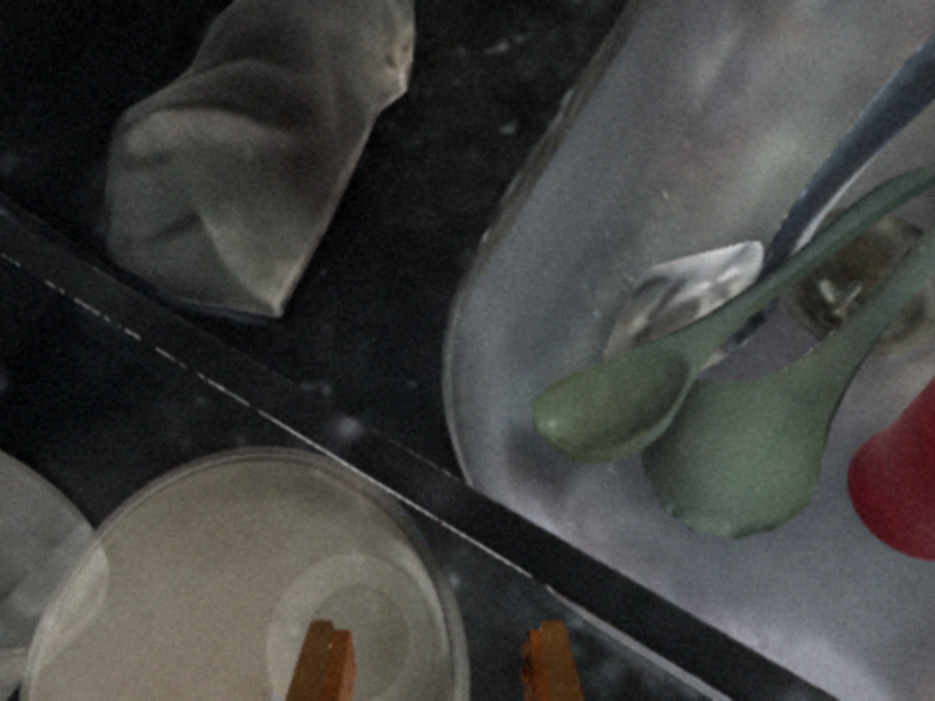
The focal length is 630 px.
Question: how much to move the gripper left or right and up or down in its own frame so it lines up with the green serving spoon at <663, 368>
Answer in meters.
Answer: To center the green serving spoon at <663, 368> on the tool axis, the gripper moves 0.095 m to the right and 0.043 m down.

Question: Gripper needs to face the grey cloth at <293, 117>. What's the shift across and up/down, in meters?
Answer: You point straight at the grey cloth at <293, 117> after moving 0.045 m to the left and 0.070 m up.

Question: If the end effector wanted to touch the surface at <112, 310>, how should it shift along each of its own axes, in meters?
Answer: Relative to the jaws and in their own frame, the surface at <112, 310> is 0.062 m to the left, 0.050 m up and 0.035 m forward.

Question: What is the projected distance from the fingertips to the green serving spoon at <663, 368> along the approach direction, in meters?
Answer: The axial distance from the jaws to the green serving spoon at <663, 368> is 0.166 m.

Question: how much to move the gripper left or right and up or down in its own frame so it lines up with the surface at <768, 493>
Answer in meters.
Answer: The alignment correction needed for the surface at <768, 493> in the gripper's frame is 0.133 m to the right and 0.078 m down.

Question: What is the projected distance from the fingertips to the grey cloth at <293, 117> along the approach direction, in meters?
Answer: To be level with the grey cloth at <293, 117>, the gripper must still advance 0.123 m.

